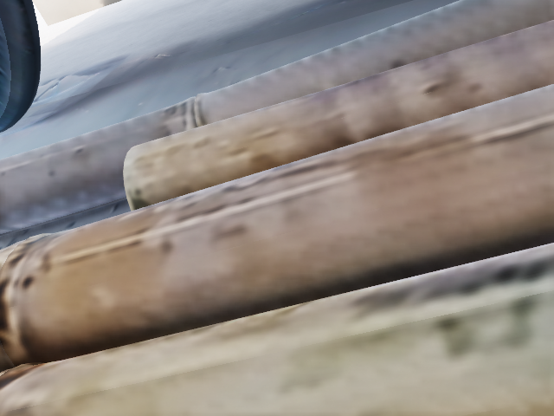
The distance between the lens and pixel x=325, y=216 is 16 cm.
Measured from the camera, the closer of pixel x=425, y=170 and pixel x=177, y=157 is pixel x=425, y=170.
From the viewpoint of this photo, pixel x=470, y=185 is 15 cm away.
